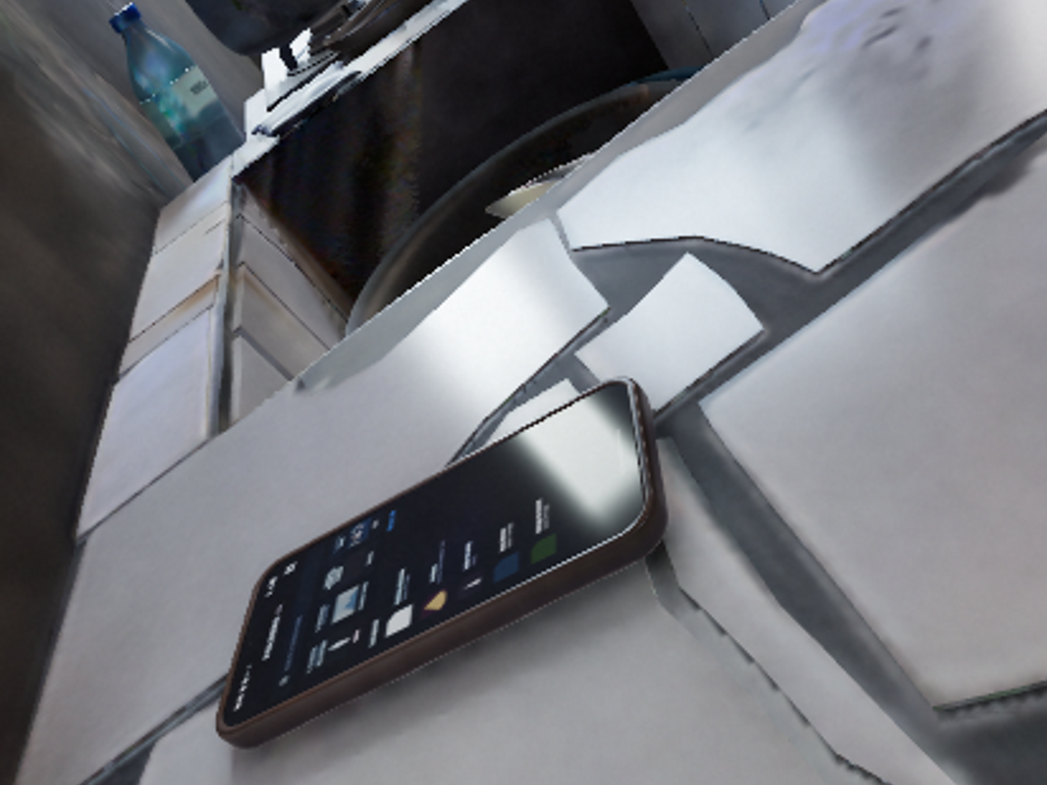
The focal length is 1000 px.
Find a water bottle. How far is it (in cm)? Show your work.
Location: (153, 54)
Endpoints: (145, 113), (203, 75)
Apparent size = sqrt((203 - 145)^2 + (113 - 75)^2) = 69 px
Real size ≈ 7.6 cm
Distance from the camera = focal length * real size / apparent size = 1000 * 7.6 / 69 = 110.1 cm
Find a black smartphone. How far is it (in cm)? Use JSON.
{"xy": [524, 499], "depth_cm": 33.1}
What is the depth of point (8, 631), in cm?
46.0
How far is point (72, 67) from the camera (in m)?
1.160
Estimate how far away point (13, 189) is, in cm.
78.9
